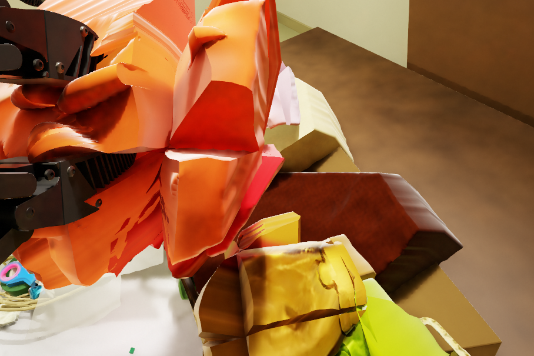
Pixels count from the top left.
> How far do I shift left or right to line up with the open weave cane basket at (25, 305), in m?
Left by 0.253 m
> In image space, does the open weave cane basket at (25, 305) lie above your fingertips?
No
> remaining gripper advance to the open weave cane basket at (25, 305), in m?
0.221 m
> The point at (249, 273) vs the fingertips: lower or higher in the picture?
Lower
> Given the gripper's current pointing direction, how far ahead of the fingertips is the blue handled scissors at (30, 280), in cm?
25.4 cm
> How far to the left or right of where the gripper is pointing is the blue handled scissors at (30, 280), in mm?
Left by 273 mm
